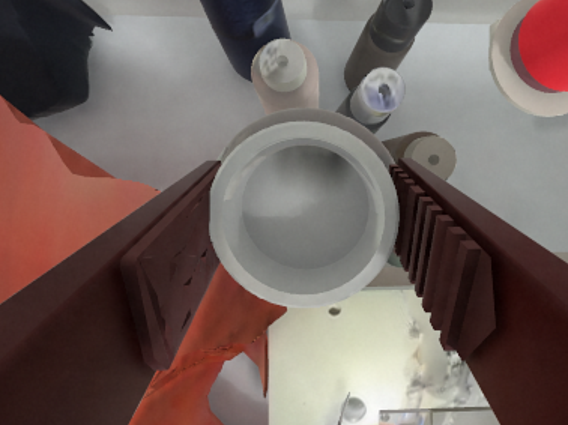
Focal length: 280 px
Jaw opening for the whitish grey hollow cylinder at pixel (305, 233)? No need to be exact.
Probably around 4 cm.
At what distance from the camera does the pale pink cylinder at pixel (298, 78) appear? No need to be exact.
Roughly 17 cm from the viewpoint.
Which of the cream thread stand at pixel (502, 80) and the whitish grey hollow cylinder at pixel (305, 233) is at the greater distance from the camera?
The cream thread stand is further.
